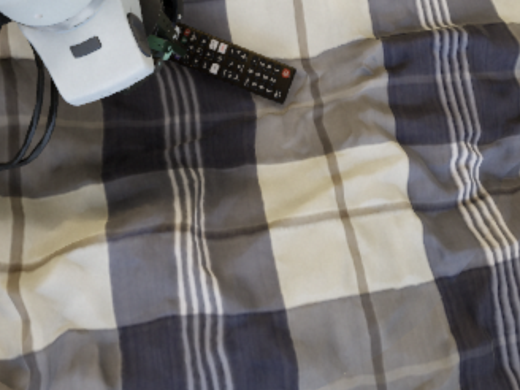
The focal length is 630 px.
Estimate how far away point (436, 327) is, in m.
0.61
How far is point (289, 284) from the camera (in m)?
0.58
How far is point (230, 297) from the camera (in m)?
0.55
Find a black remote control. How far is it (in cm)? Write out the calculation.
Pixel: (243, 76)
Edges: (223, 80), (237, 44)
Size in the image = √((237 − 223)² + (80 − 44)²) = 39 px
Real size ≈ 4.2 cm
Distance = focal length × real size / size in the image = 630 × 4.2 / 39 = 67.8 cm
